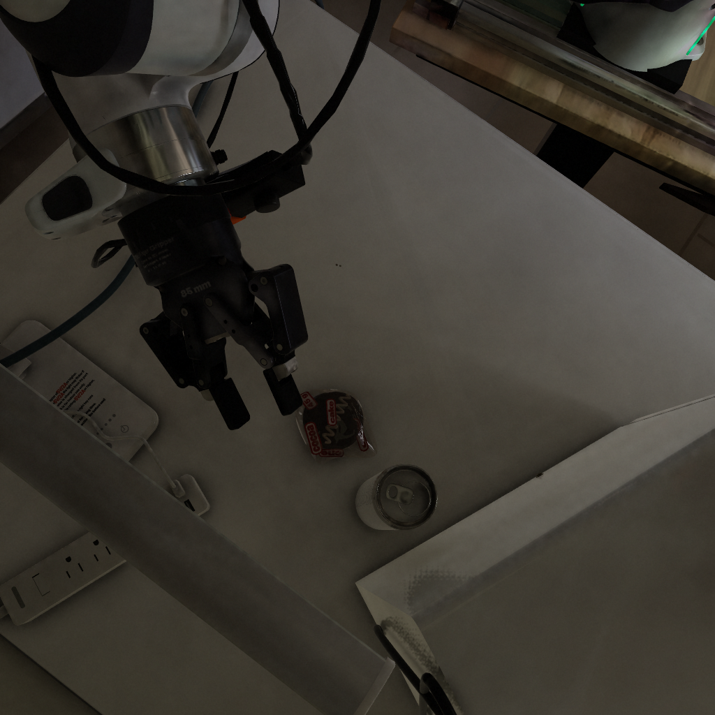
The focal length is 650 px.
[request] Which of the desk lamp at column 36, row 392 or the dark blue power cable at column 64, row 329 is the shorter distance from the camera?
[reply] The desk lamp.
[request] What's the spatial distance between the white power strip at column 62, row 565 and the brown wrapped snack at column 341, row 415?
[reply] Looks like 30.7 centimetres.
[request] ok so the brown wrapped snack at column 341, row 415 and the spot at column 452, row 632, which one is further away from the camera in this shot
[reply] I think the brown wrapped snack at column 341, row 415.
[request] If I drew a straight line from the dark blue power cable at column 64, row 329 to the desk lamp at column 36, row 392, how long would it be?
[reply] About 32.8 centimetres, straight-line.
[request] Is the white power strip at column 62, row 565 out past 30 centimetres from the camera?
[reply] yep
